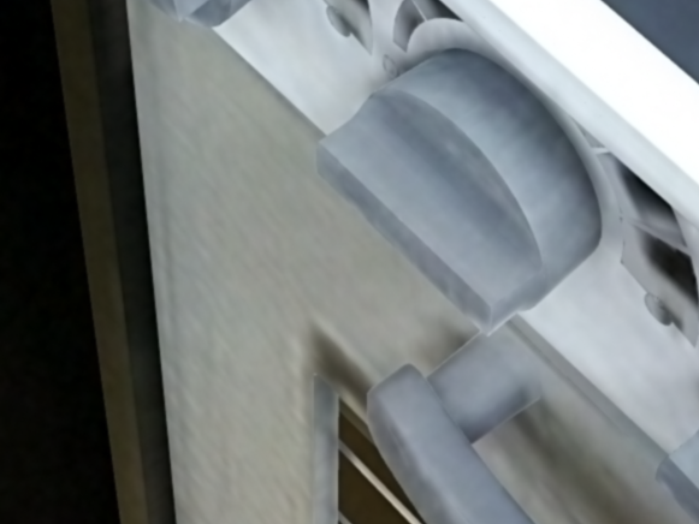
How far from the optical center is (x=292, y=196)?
556 millimetres

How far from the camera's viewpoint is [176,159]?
595 millimetres

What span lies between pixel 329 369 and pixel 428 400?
91 mm

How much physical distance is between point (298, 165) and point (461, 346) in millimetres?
44

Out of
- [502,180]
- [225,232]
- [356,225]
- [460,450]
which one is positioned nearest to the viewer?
[502,180]

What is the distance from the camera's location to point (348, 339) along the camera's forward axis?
0.58 meters

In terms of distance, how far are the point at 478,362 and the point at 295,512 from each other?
16.0cm

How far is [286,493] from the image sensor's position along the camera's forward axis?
660mm

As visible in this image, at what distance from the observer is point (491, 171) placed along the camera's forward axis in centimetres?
43.7

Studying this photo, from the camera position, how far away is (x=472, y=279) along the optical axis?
17.37 inches

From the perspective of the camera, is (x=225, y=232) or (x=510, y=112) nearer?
(x=510, y=112)

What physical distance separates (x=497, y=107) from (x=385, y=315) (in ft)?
0.39

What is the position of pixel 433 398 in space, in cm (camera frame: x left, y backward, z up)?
(-1.4, -50.5, -2.2)

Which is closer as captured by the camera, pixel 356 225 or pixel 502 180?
pixel 502 180

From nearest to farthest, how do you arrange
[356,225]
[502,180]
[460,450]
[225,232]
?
[502,180] → [460,450] → [356,225] → [225,232]

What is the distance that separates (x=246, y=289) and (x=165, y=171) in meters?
0.03

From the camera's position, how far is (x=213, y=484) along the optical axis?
70.1cm

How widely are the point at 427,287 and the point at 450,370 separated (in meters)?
0.02

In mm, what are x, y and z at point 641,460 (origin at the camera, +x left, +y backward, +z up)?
(-48, -499, -32)

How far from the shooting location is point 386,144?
45.3cm

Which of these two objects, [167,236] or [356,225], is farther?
[167,236]

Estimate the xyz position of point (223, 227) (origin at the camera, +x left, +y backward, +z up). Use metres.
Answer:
(0.025, -0.596, 0.007)

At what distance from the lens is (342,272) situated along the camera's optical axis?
1.832 ft
